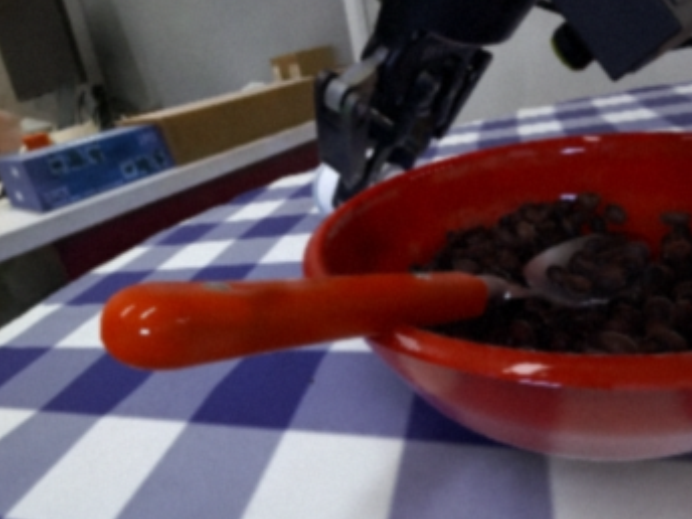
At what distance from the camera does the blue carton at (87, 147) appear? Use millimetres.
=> 635
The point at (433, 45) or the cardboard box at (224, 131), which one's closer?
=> point at (433, 45)
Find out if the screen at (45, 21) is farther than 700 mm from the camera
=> Yes.
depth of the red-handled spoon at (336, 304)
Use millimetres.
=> 82
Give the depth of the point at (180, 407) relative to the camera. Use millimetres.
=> 177
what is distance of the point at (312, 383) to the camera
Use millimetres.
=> 173
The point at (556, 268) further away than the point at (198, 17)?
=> No.
